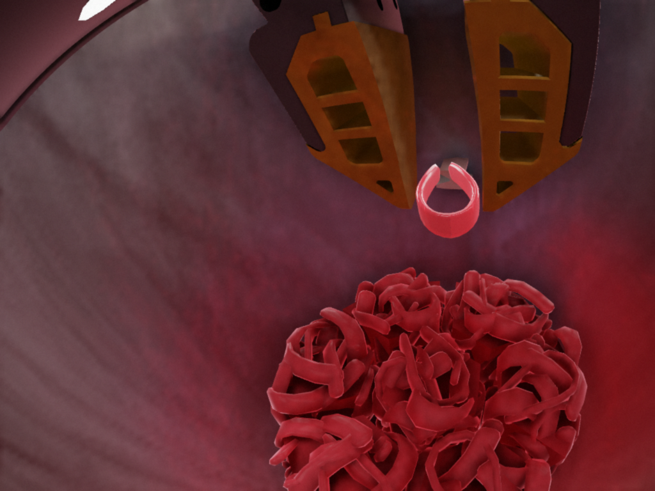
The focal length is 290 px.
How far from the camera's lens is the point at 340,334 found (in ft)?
0.427

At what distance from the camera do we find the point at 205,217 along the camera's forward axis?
10.5 centimetres

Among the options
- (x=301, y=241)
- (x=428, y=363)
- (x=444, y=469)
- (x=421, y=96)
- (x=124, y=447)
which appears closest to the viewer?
(x=124, y=447)

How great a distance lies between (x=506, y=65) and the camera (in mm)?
84

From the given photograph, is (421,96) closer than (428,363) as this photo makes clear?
No

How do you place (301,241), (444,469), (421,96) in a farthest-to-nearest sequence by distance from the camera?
1. (301,241)
2. (421,96)
3. (444,469)

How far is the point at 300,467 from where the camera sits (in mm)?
81

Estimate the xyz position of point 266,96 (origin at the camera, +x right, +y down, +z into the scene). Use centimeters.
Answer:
(-2.6, -6.4, 10.9)

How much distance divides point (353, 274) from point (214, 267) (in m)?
0.081

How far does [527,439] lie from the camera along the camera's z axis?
6.7 cm

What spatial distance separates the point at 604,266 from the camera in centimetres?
7.4

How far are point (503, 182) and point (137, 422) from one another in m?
0.116

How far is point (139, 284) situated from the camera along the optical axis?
0.074 metres

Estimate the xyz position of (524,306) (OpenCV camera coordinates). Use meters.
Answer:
(0.087, 0.027, 0.103)

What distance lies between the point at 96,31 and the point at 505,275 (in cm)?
18.0

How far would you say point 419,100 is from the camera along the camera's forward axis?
0.114 meters

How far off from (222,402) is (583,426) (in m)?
0.158

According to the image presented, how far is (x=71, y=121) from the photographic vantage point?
2.09 inches

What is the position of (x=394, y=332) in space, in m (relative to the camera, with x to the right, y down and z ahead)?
(0.030, 0.039, 0.122)

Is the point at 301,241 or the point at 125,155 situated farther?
the point at 301,241

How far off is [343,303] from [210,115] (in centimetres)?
12.5

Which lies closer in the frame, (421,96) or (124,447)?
(124,447)

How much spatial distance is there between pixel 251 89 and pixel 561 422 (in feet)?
0.588
